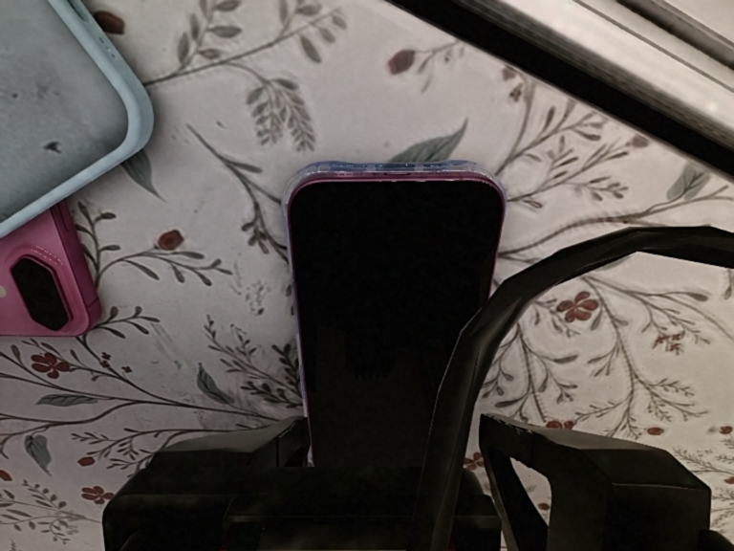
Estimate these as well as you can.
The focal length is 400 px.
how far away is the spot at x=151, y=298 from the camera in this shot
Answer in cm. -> That's 16.7 cm.
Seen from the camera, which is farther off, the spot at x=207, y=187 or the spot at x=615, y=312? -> My answer is the spot at x=615, y=312.
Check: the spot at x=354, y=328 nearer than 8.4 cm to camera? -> No
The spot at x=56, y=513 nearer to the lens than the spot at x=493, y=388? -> No
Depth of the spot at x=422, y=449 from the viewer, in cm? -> It's roughly 18.7 cm from the lens.
